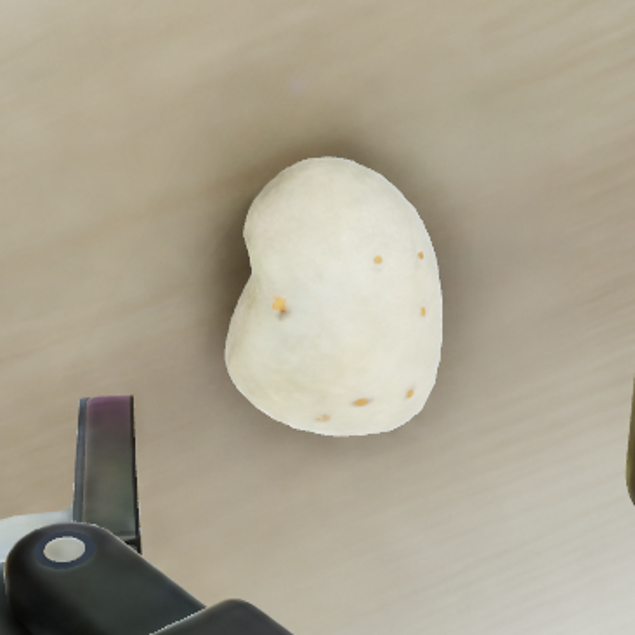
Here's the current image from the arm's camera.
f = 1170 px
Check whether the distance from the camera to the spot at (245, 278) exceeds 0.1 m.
yes
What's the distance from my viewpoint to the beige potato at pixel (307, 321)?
0.21 m
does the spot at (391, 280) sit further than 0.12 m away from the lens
yes
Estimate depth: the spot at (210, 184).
0.23 m
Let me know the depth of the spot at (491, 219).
0.24 m
